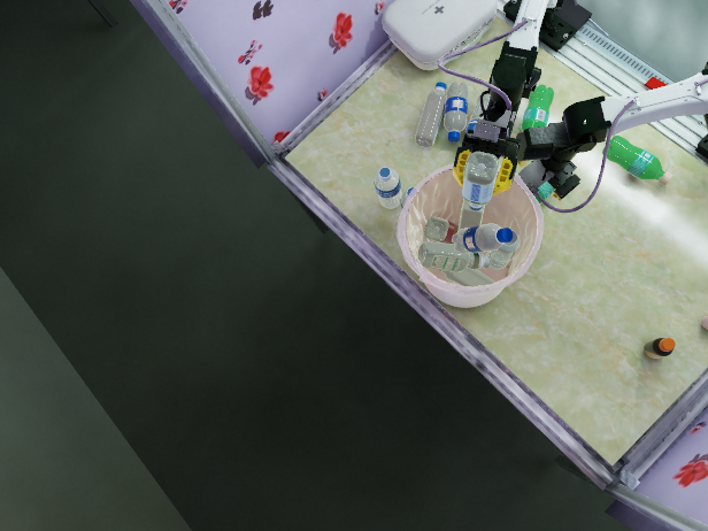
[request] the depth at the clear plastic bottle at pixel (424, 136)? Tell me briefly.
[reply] It's about 1.41 metres away.
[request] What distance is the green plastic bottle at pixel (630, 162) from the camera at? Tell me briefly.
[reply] It's roughly 1.32 metres from the lens.
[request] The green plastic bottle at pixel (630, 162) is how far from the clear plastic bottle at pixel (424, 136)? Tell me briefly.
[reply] 0.49 metres
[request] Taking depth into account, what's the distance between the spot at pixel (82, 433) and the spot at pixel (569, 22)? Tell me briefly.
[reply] 2.04 metres or so.
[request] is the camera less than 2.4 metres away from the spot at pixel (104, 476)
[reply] Yep
